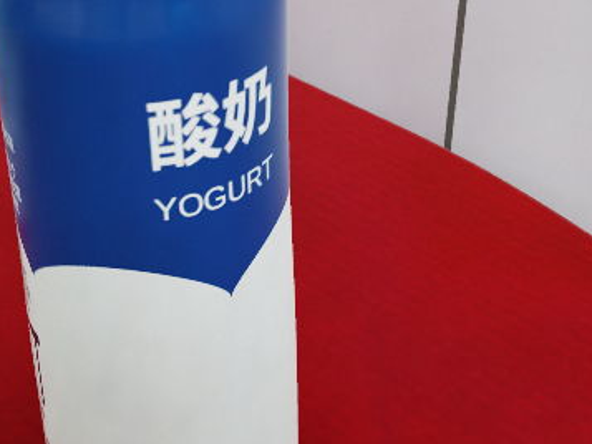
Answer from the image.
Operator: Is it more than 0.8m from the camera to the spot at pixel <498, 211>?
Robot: No.
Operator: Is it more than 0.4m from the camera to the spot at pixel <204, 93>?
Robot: No.
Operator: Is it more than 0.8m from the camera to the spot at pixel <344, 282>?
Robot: No.
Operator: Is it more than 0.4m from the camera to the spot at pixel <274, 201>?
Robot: No.
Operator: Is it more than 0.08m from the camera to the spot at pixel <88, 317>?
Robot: Yes.
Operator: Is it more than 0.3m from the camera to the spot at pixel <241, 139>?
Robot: No.
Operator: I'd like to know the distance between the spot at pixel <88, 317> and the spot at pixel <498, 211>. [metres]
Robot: 0.207m.
